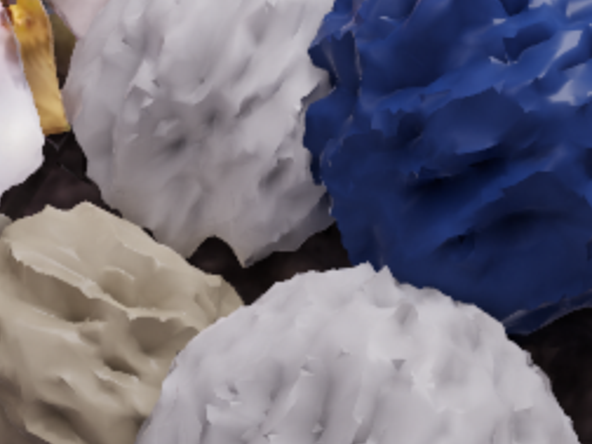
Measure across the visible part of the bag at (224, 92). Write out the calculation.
Physical size ≈ 21.1 cm
Endpoints: (66, 83), (324, 98)
Size in pixels = √((324 - 66)² + (98 - 83)²) = 258 px
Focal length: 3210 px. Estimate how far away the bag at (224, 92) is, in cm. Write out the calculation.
Depth = focal length · physical size / size in pixels = 3210 · 21.1 / 258 = 262.5 cm
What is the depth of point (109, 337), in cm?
237.6
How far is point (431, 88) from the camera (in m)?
2.336
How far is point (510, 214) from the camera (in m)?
2.322
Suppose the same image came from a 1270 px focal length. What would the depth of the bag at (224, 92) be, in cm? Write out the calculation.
Depth = focal length · physical size / size in pixels = 1270 · 21.1 / 258 = 103.9 cm
